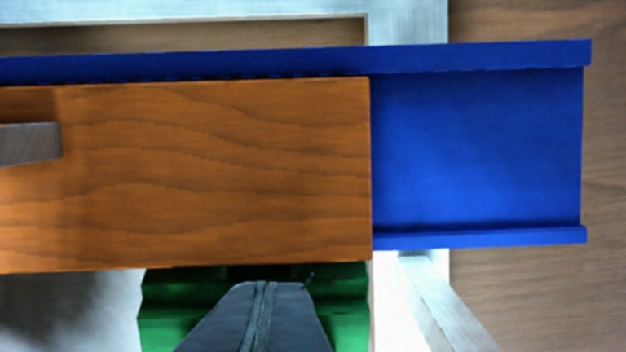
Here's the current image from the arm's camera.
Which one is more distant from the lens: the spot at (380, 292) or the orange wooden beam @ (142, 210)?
The spot at (380, 292)
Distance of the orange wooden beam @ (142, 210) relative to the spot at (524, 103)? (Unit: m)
0.065 m
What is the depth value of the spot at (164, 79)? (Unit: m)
0.104 m
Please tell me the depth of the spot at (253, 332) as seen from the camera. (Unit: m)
0.065 m
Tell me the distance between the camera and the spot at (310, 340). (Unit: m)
0.064 m
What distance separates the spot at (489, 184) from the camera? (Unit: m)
0.110 m
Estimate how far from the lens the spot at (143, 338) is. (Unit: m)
0.094 m
